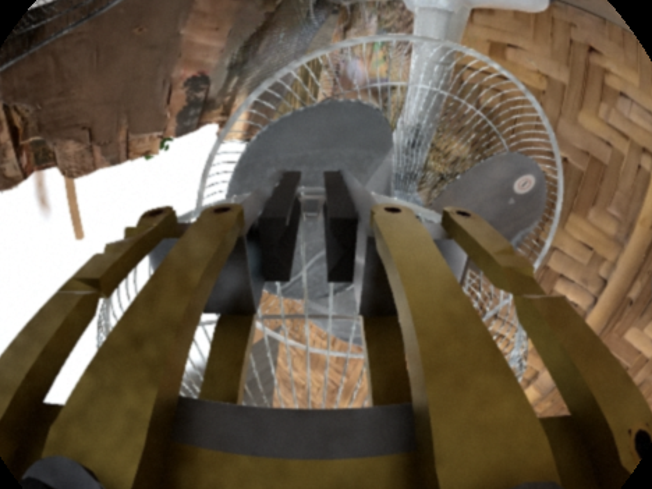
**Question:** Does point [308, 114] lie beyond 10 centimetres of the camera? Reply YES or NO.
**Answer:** YES

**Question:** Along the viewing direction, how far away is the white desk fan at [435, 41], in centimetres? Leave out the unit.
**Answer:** 15.5

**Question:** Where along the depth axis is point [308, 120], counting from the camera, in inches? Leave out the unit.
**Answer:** 9.0

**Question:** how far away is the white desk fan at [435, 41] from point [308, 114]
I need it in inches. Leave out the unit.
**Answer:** 5.3

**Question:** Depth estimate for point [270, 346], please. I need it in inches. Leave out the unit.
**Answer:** 73.4

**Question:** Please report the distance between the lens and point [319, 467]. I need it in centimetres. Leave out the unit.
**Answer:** 1.6

